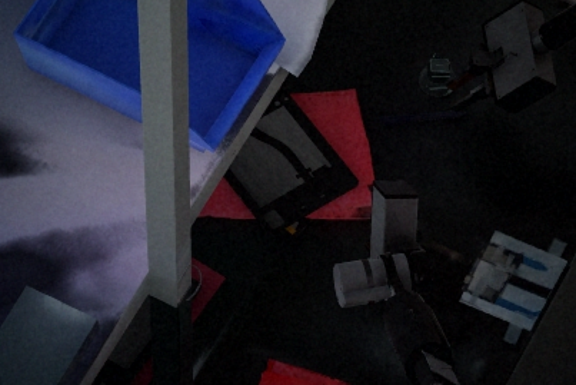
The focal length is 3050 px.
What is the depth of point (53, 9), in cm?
396.6
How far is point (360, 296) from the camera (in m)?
3.770
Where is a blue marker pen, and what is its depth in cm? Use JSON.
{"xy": [388, 122], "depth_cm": 451.8}
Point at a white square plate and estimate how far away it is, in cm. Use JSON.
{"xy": [496, 271], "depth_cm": 439.7}
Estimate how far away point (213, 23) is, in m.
4.009
